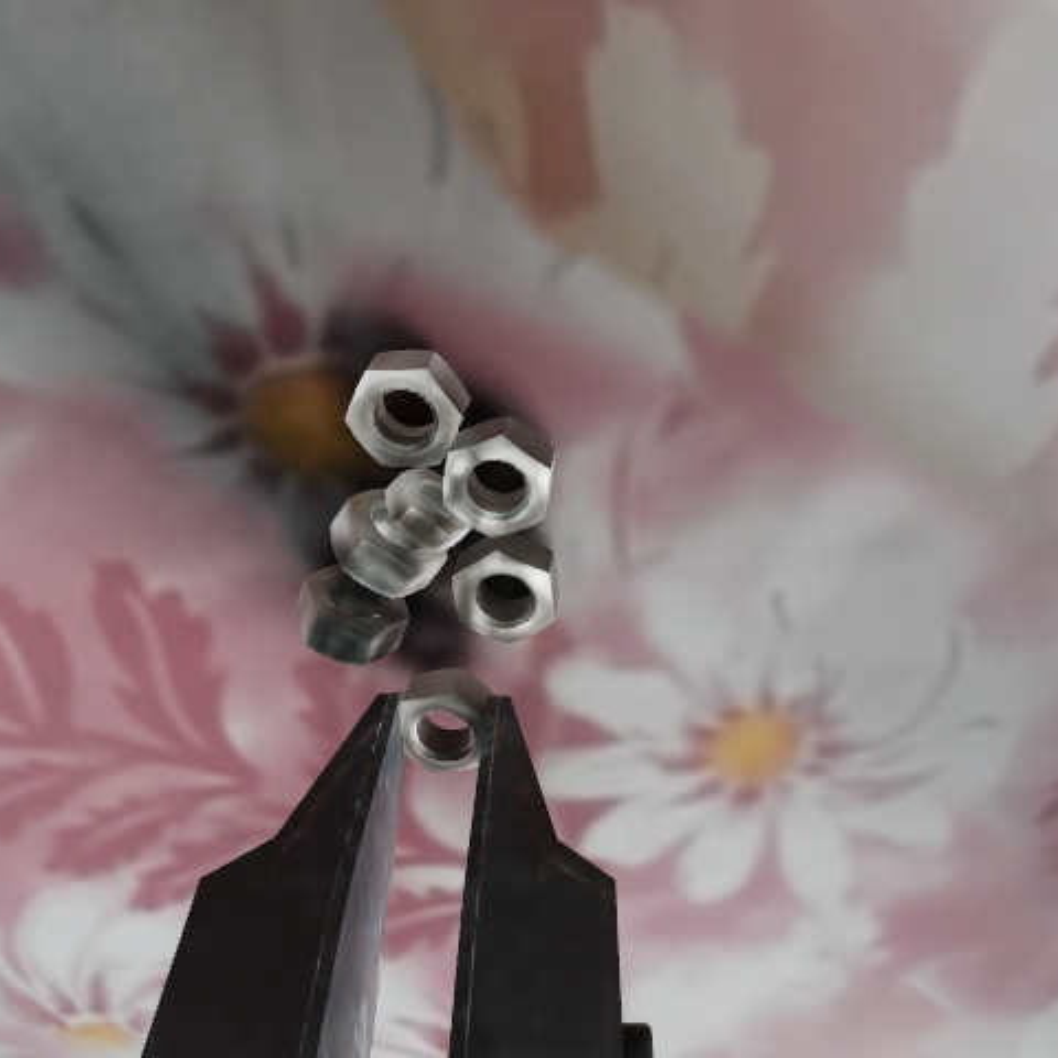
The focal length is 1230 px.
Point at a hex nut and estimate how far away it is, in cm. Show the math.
Location: (428, 750)
Edge pixels: (432, 771), (453, 668)
Size in pixels = sqrt((453 - 432)^2 + (771 - 668)^2) = 105 px
True size: about 1.2 cm
Distance = focal length * true size / size in pixels = 1230 * 1.2 / 105 = 14.1 cm
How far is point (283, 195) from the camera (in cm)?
11.4
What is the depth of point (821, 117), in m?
0.105
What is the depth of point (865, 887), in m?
0.151
